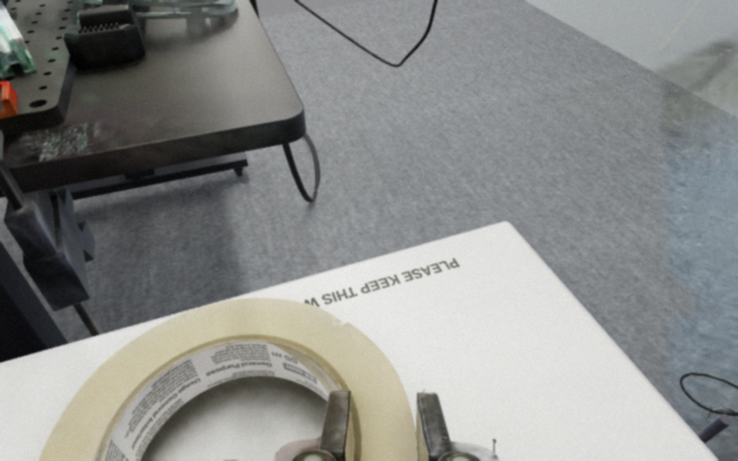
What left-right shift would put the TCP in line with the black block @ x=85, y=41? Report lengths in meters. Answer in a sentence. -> The left/right displacement of the black block @ x=85, y=41 relative to the tool tip is 0.22 meters left.
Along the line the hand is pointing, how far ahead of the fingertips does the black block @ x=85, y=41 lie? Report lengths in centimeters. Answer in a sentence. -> The axial distance from the jaws to the black block @ x=85, y=41 is 26 centimeters.
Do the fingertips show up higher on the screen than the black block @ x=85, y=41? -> No.
